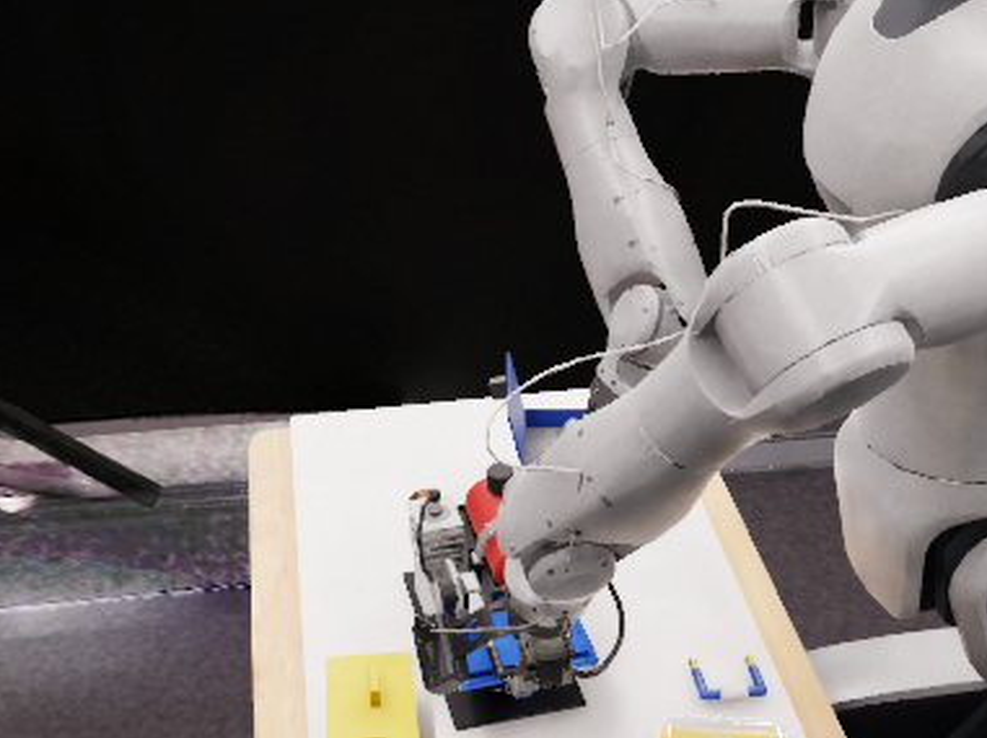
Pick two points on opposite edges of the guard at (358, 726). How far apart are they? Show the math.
Physical span ≈ 8.8 cm
Endpoints: (326, 729), (416, 722)
Apparent span = √((416 - 326)² + (729 - 722)²) = 90 px
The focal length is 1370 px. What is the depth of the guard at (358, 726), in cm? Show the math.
Depth = focal length · physical span / apparent span = 1370 · 8.8 / 90 = 134.0 cm
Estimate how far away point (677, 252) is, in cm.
134.3
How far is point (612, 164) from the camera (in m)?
1.36
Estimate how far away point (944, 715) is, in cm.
182.4
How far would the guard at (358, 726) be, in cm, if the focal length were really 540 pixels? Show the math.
Depth = focal length · physical span / apparent span = 540 · 8.8 / 90 = 52.8 cm
